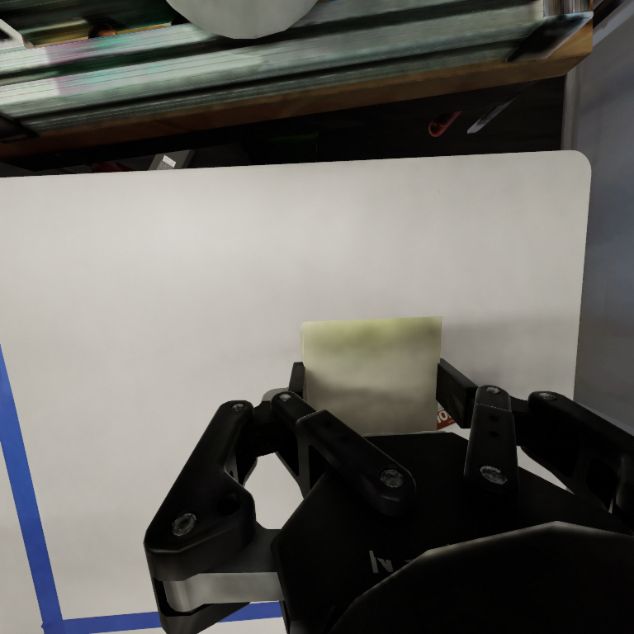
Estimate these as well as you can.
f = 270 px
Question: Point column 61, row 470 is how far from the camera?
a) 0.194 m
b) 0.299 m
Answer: b) 0.299 m

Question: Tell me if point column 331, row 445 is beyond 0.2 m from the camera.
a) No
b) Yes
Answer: a) No

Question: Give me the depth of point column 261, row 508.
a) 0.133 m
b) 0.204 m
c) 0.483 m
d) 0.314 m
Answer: d) 0.314 m

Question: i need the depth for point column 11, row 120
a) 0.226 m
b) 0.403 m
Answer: a) 0.226 m

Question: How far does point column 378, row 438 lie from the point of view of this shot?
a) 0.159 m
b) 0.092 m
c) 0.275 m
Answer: b) 0.092 m

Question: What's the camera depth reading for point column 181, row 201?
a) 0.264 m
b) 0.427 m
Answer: a) 0.264 m

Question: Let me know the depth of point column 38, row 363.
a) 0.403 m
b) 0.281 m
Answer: b) 0.281 m

